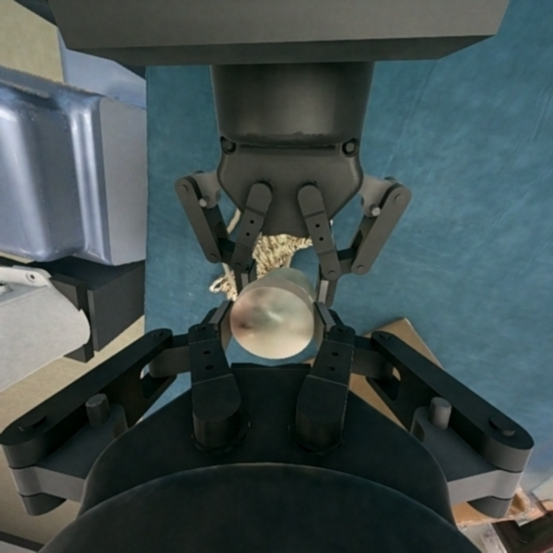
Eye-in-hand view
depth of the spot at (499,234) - 261 mm
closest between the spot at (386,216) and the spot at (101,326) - The spot at (386,216)
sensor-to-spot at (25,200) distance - 297 mm
